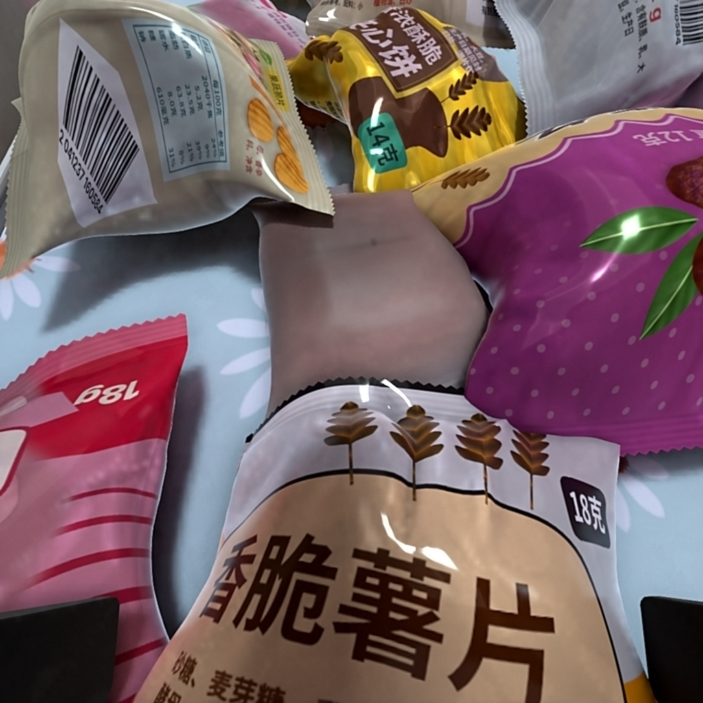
distance between pixel column 375, row 265 and the beige snack bag @ column 91, row 125: 9.0 centimeters.
pixel column 675, row 68 distance to camera: 10.9 centimeters.
direct distance pixel column 231, row 428–pixel column 147, row 445: 3.3 centimeters.
farther target (pixel column 231, row 428, pixel column 147, row 445): Pixel column 231, row 428.
pixel column 180, row 38 distance from lens: 9.3 centimeters.
farther from lens, the beige snack bag @ column 91, row 125 or pixel column 495, row 60: Pixel column 495, row 60.
